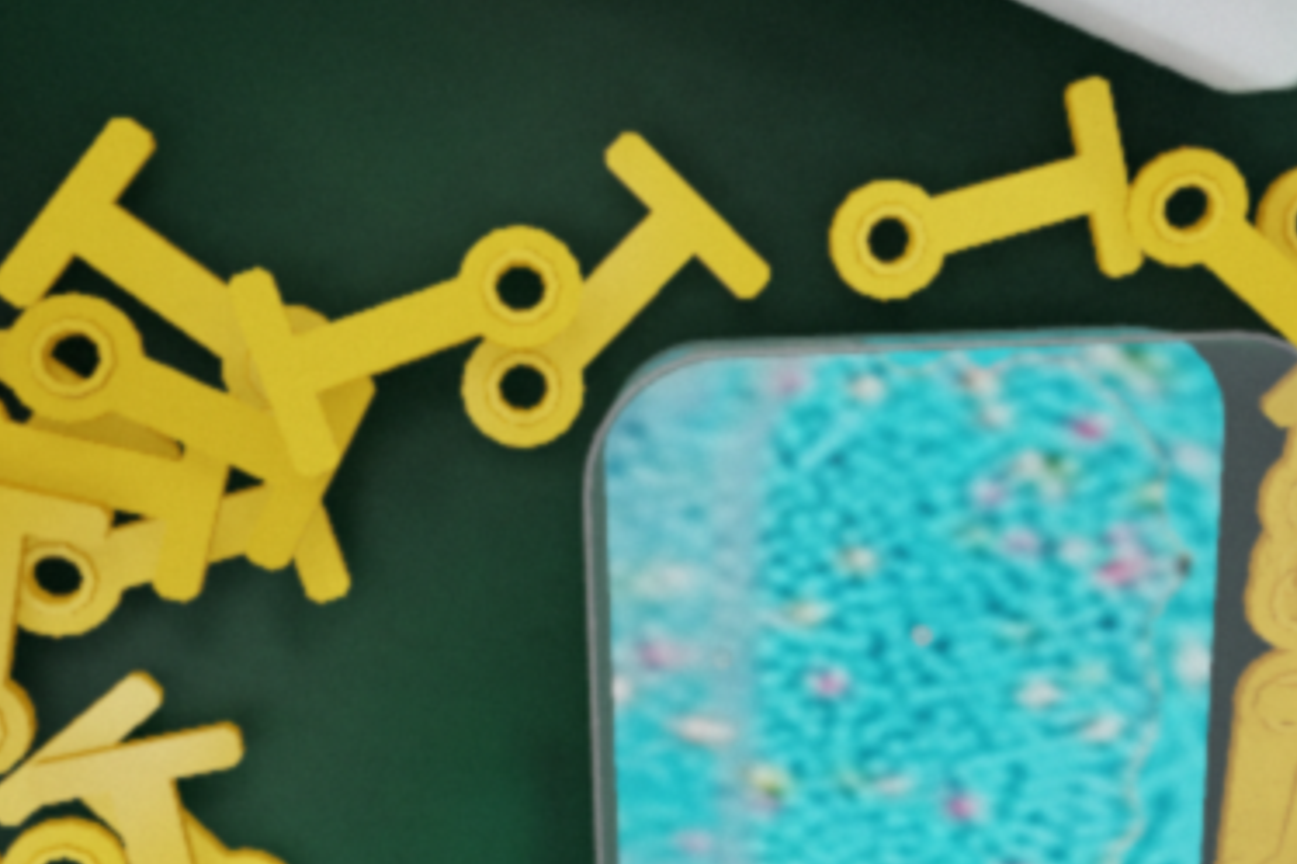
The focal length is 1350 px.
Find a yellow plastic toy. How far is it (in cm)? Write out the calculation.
Pixel: (105, 581)
Opposite edges: (21, 589), (155, 569)
Size in pixels = sqrt((155 - 21)^2 + (589 - 569)^2) = 135 px
Physical size ≈ 2.1 cm
Depth = focal length * physical size / size in pixels = 1350 * 2.1 / 135 = 21.0 cm
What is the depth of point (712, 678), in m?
0.23
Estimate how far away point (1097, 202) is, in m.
0.24
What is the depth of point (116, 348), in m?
0.21
